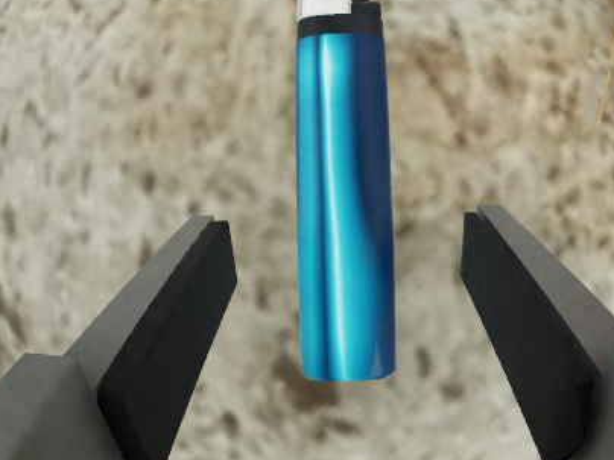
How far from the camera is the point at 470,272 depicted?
0.235 ft

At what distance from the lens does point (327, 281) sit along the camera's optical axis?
8.0cm

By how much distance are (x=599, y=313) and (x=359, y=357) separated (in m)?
0.045

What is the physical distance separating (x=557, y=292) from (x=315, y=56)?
59mm

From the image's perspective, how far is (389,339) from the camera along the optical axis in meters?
0.080

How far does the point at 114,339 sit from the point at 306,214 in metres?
0.044

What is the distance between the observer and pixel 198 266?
0.205 feet

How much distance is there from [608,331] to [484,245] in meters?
0.026

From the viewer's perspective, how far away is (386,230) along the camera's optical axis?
8.1 cm

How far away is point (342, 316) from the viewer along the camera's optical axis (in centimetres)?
8.0

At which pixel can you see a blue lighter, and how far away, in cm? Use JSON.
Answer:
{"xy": [360, 240], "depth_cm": 8.0}

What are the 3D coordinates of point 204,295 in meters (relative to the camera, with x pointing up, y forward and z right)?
(-0.009, 0.064, -0.015)

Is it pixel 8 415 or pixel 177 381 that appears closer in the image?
pixel 8 415

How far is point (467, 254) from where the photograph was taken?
0.073 meters

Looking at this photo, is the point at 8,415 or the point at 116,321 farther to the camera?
the point at 116,321

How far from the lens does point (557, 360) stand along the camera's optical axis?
3.8cm

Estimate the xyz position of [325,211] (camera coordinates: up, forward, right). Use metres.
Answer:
(0.003, 0.081, 0.003)
